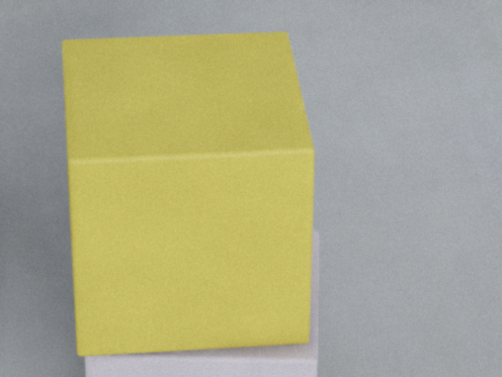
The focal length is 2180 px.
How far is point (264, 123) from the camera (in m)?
0.543
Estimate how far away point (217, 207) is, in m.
0.539
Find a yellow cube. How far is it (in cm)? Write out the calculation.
Position in the image: (154, 185)
Opposite edges: (185, 35), (200, 349)
Apparent span = √((200 - 185)² + (349 - 35)²) = 314 px
True span ≈ 8.3 cm
Depth = focal length · true span / apparent span = 2180 · 8.3 / 314 = 57.6 cm
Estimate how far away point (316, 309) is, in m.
0.581
